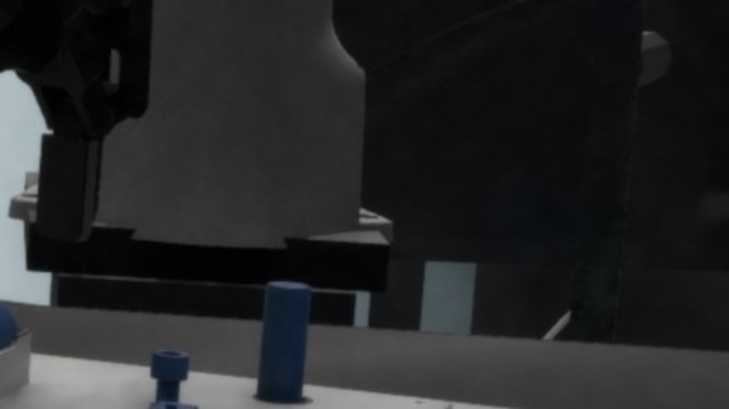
the blue short rod near (277, 329), width
Give it in cm. Tell me briefly.
Approximately 1.5 cm.
From end to end, how long is the blue short rod near (277, 329) (cm)? Answer in a sentence.
I'd guess 4.2 cm.
What is the distance between the camera and the blue short rod near (277, 329) (cm)? Tell me briefly.
113.7 cm, roughly.
